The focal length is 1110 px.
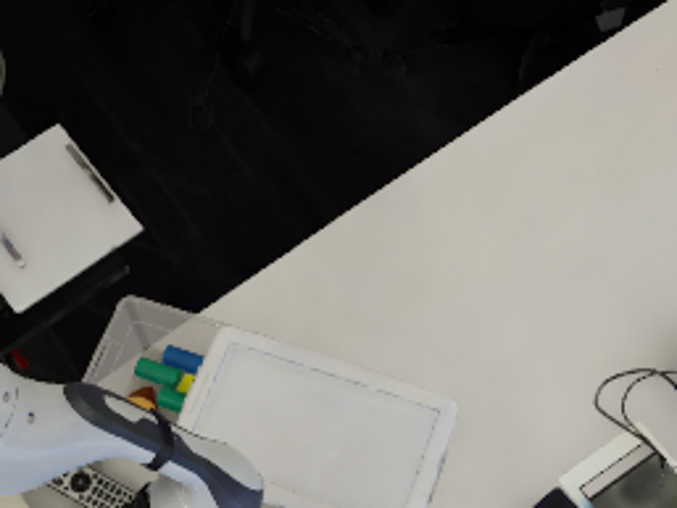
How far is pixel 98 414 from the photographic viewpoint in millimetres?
999

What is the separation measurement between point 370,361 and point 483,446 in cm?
19.8

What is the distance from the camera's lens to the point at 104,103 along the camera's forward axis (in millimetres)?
2687

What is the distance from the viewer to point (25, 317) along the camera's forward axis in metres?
1.455

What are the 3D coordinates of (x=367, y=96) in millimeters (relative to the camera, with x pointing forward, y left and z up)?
(2669, -68, 368)

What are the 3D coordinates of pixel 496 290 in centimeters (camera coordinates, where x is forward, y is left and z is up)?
(160.8, -22.7, -5.4)

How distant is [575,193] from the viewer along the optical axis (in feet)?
5.495

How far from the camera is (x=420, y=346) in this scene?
157.4 centimetres

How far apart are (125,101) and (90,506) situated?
1.419 meters

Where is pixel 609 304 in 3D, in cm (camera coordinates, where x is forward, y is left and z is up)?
(159.2, -38.7, -7.2)

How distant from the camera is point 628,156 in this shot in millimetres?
1700

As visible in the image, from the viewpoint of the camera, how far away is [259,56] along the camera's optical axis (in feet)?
8.960

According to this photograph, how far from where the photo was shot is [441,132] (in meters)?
2.616

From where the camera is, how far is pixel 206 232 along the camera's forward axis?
99.24 inches
